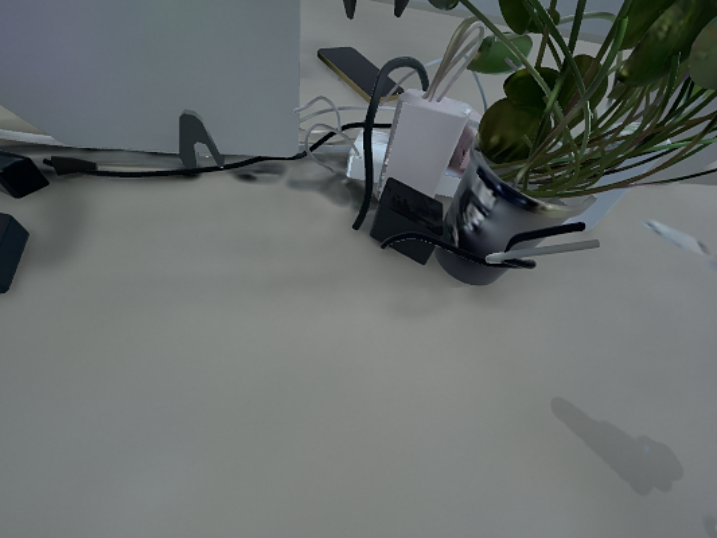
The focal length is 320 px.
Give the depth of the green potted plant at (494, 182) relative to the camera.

The depth is 8.9 inches.

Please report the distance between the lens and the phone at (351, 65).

20.9 inches from the camera.

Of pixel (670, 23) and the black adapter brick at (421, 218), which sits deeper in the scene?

Probably the black adapter brick at (421, 218).

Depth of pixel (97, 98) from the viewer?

Around 11.3 inches.

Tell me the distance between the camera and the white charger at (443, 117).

It's roughly 11.2 inches from the lens.

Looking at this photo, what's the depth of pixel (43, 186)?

12.2 inches.

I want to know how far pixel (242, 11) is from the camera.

9.7 inches or so.

